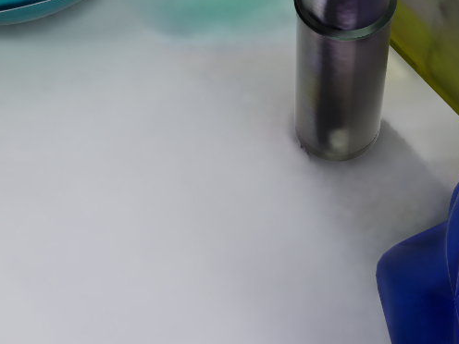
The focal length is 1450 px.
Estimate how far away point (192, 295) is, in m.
1.10
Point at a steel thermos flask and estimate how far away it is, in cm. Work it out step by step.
Position in the image: (352, 92)
Opposite edges: (295, 66), (385, 72)
Apparent span = √((385 - 295)² + (72 - 66)²) = 90 px
Real span ≈ 6.7 cm
Depth = focal length · real span / apparent span = 1450 · 6.7 / 90 = 107.9 cm
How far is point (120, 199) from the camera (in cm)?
115.1
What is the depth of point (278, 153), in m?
1.16
